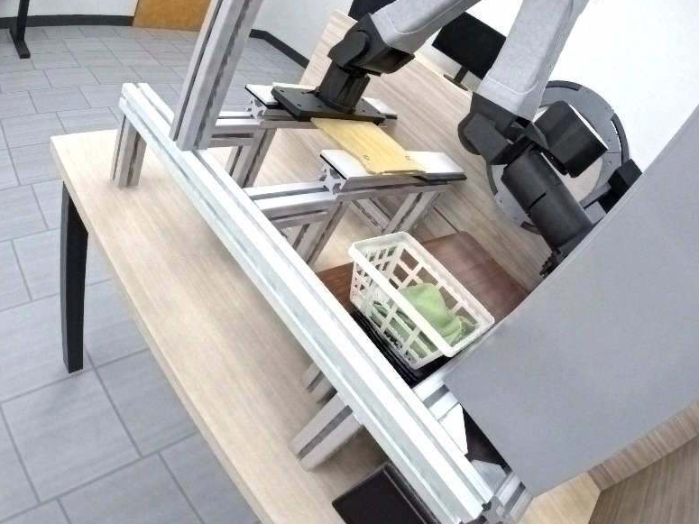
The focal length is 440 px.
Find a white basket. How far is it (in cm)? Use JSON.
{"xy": [400, 239], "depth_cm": 48.4}
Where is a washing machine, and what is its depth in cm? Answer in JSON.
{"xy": [685, 274], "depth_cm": 21.9}
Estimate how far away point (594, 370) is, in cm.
28.7
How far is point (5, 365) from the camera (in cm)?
106.1
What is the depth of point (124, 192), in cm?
63.3
